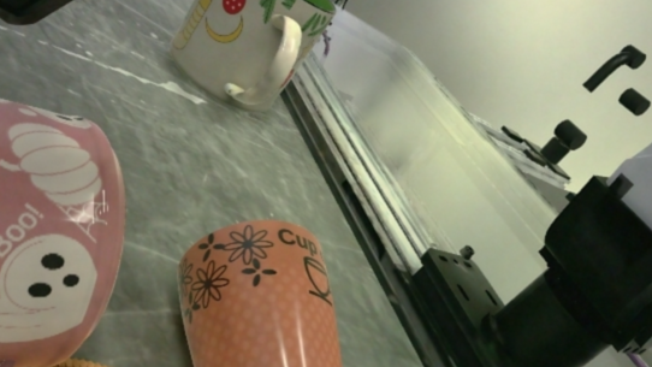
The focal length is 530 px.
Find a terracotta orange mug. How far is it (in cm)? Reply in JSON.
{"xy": [260, 348], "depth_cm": 20.3}
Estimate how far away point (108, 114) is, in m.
0.339
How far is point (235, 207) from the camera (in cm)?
35.1
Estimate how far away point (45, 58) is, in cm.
34.2
